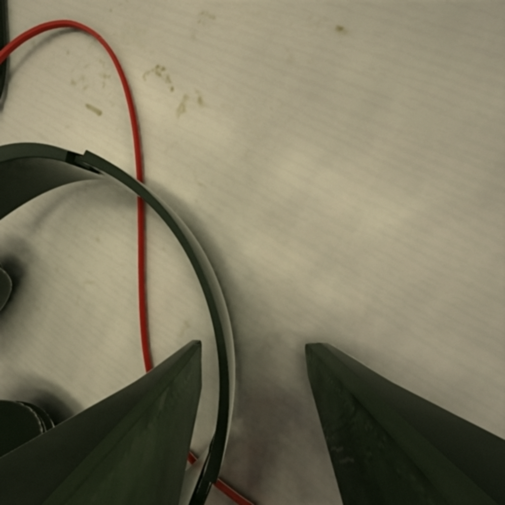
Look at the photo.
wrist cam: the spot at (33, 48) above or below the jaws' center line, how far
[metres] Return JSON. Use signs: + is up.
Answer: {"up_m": 0.169}
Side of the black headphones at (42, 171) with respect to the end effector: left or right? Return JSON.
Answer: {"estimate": "left"}
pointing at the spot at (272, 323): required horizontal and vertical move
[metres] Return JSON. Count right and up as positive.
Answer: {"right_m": 0.007, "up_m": 0.017}
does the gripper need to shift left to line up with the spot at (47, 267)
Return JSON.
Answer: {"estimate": true}
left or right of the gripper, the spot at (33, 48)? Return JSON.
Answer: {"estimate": "left"}
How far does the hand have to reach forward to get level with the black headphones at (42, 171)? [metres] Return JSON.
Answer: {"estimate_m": 0.006}
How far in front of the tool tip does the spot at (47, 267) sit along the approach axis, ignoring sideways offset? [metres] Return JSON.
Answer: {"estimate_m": 0.040}
